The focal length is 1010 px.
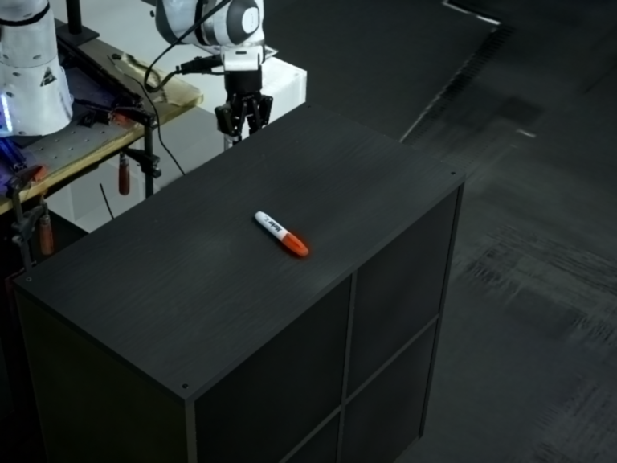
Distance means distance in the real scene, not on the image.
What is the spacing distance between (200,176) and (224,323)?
395 mm

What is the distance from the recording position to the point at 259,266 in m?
1.670

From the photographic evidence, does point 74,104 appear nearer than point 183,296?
No

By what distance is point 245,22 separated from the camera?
6.036 ft

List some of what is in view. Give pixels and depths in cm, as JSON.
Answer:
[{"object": "white marker", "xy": [277, 231], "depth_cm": 171.9}]

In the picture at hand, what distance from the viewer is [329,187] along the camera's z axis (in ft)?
6.071

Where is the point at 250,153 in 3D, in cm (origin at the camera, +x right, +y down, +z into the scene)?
(-11.2, -15.0, 192.9)

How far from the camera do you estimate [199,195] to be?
1.816 meters

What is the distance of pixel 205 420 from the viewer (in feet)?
4.967

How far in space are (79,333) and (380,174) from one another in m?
0.649

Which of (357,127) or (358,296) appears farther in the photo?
(357,127)

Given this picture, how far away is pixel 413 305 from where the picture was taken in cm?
198.4

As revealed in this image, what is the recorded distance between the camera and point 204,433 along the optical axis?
1529 millimetres

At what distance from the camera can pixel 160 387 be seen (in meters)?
1.466

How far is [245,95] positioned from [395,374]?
646 mm

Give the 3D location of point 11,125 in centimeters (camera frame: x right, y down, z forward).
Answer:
(-56.1, -20.0, 190.3)

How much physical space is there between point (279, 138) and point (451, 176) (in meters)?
0.344

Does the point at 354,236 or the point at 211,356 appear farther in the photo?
the point at 354,236
